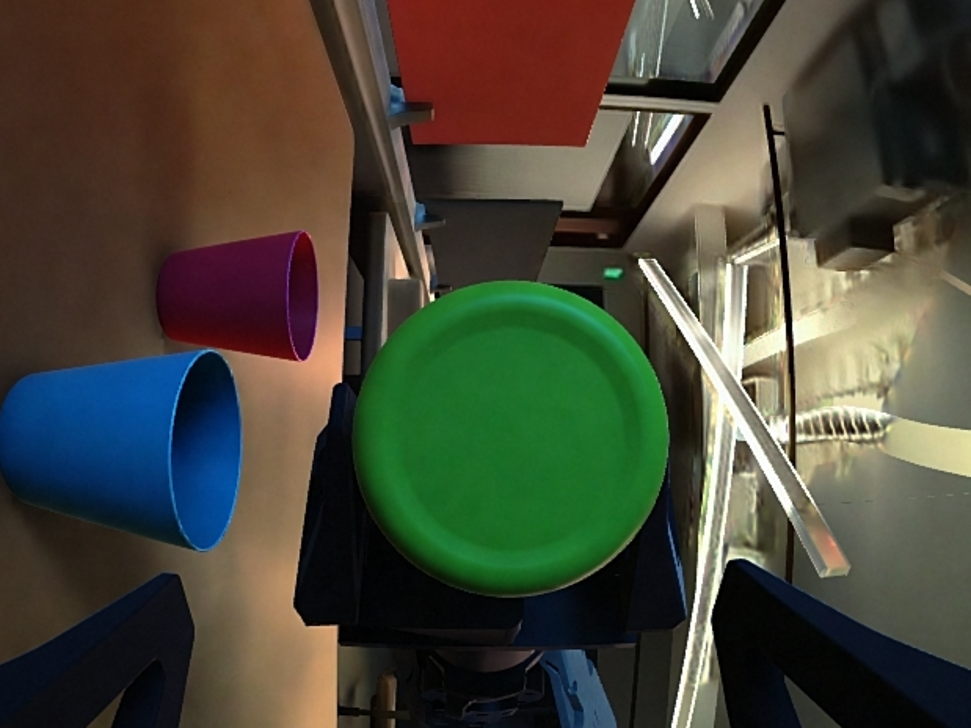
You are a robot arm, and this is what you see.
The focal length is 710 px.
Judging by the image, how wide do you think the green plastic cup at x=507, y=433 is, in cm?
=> Probably around 5.4 cm.
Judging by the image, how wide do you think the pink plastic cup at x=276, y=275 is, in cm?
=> Probably around 6.4 cm.
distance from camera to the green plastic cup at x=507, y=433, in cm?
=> Somewhere near 11.8 cm.
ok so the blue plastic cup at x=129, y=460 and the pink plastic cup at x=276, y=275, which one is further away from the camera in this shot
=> The pink plastic cup is the farther one.
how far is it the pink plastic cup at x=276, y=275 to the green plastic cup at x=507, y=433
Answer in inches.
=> Straight line: 11.2 in.
